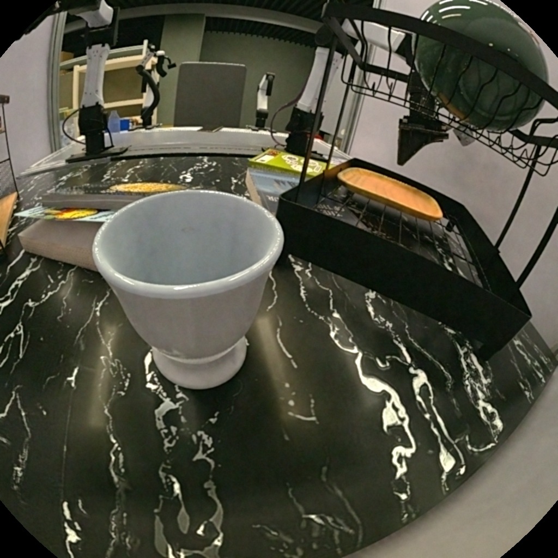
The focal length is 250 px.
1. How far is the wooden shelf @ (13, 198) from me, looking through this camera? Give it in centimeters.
26.1
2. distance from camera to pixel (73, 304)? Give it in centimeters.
16.1
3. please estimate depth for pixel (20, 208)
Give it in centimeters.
26.6
